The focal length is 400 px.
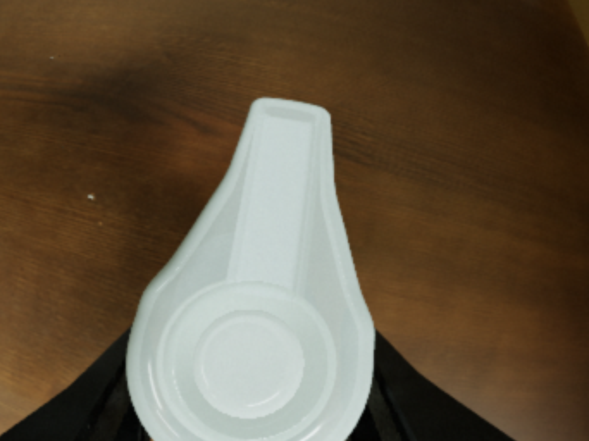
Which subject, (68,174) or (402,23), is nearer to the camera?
(68,174)

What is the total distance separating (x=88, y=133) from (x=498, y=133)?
0.986 ft

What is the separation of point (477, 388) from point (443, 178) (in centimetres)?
13.8

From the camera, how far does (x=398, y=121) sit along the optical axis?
0.898ft

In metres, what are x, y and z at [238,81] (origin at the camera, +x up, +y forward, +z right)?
(0.096, 0.267, -0.037)

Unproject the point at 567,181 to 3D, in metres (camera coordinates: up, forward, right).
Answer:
(0.030, 0.283, 0.227)

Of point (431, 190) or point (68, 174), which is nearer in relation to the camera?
point (68, 174)

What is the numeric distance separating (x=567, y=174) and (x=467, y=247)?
0.13 metres

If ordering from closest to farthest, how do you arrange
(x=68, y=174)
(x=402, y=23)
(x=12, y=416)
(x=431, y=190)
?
(x=12, y=416) < (x=68, y=174) < (x=431, y=190) < (x=402, y=23)

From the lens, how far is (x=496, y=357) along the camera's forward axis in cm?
22.6

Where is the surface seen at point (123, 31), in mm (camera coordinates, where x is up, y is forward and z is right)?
(149, 272, -131)

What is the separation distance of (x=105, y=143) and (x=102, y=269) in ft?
0.28

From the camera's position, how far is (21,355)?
0.608ft

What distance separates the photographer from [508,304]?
0.784 feet

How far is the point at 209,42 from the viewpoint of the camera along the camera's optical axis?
0.28 meters

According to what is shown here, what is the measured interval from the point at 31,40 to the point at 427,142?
1.060 feet

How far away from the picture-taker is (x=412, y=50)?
302mm

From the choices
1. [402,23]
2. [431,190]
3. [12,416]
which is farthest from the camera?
[402,23]

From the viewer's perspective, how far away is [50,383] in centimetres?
18.4

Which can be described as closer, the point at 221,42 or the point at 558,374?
the point at 558,374

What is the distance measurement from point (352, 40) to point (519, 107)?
15.3 centimetres

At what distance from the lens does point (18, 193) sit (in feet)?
0.71

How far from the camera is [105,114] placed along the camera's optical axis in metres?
0.24
